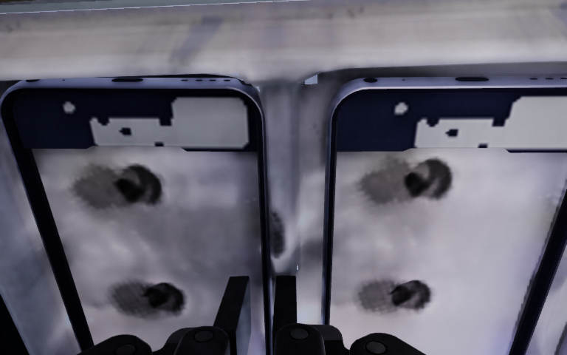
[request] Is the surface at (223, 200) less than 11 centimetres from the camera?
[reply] no
